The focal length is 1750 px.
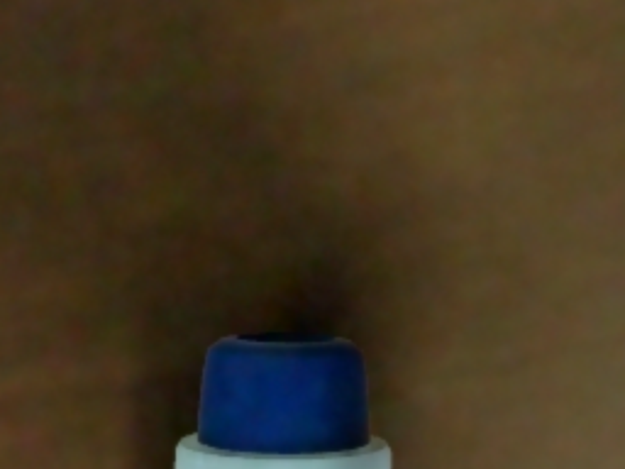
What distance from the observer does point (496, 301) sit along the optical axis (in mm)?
139

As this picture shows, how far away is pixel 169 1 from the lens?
139 millimetres

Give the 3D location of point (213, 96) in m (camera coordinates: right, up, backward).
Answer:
(-0.008, 0.011, -0.140)

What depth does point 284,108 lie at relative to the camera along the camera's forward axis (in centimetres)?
13.9

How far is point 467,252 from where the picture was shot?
0.455ft

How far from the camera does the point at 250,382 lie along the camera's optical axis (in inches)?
4.98

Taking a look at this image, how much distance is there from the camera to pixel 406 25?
13.8 cm

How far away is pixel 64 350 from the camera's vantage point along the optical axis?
141 mm

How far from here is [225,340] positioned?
13.1cm

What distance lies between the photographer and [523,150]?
13.8 centimetres

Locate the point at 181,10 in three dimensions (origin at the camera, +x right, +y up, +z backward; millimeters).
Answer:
(-10, 17, -139)

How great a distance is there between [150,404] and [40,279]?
0.043 ft

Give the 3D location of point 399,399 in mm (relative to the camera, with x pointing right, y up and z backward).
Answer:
(7, -13, -140)
